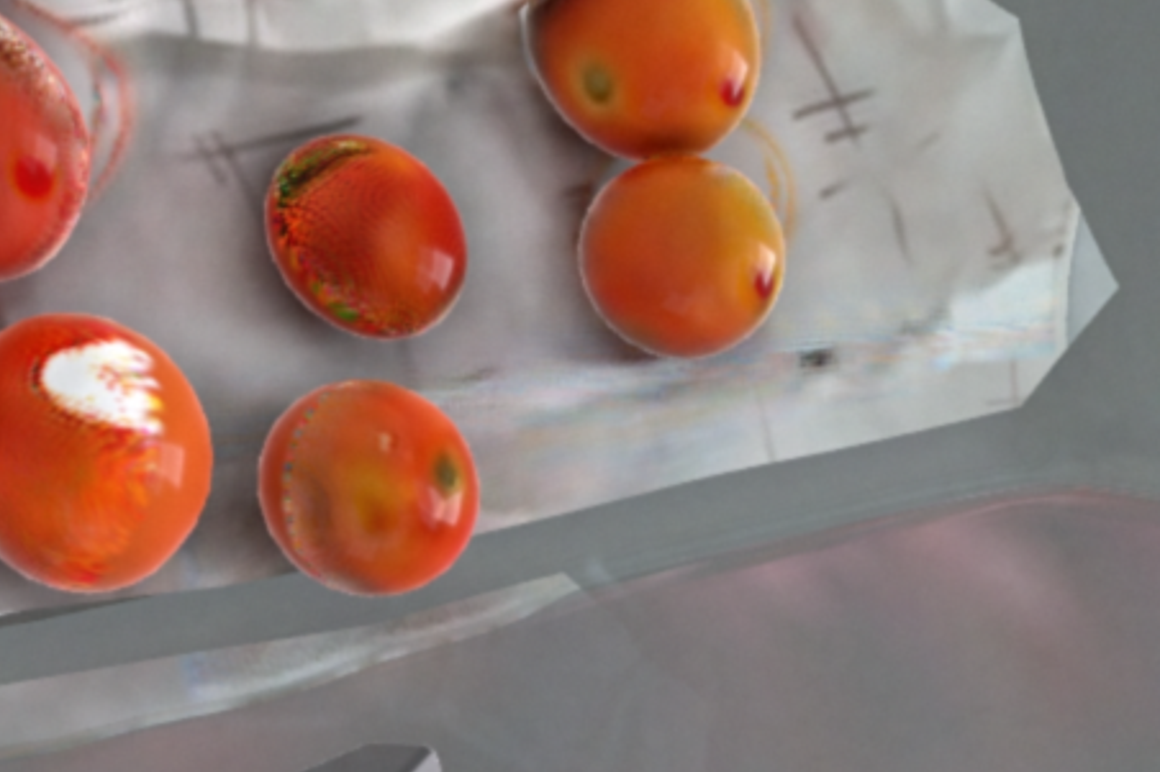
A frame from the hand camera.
Question: How wide does the orange tomato @ (388, 514) measure? Use a full sentence.
Answer: The orange tomato @ (388, 514) is approximately 4.6 centimeters in width.

Question: How far away does the tomato @ (91, 498) sit from the point where this was shot? Use a full sentence.
Answer: Seen from the camera, the tomato @ (91, 498) lies at a depth of 34.6 centimeters.

